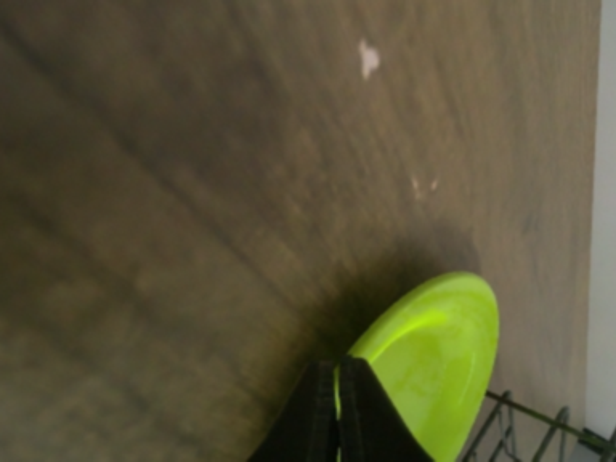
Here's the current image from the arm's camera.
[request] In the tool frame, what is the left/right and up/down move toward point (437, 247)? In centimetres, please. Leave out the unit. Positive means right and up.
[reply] 4.5, -1.6
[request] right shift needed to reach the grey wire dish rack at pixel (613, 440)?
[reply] Yep.
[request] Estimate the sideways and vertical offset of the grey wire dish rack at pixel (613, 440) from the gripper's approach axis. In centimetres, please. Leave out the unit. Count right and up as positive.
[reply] 14.7, -12.8
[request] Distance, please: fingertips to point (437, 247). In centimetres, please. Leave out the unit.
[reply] 10.6
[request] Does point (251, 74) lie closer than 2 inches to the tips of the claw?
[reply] Nope.
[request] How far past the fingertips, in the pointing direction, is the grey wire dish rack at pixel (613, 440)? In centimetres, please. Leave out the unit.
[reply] 8.3
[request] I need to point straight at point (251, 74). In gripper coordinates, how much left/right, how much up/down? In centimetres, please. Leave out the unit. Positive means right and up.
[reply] -1.9, 6.1
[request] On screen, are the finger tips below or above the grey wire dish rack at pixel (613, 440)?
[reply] Above.
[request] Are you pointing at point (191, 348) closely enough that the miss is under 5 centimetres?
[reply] Yep.
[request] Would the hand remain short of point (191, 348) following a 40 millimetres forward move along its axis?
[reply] Nope.
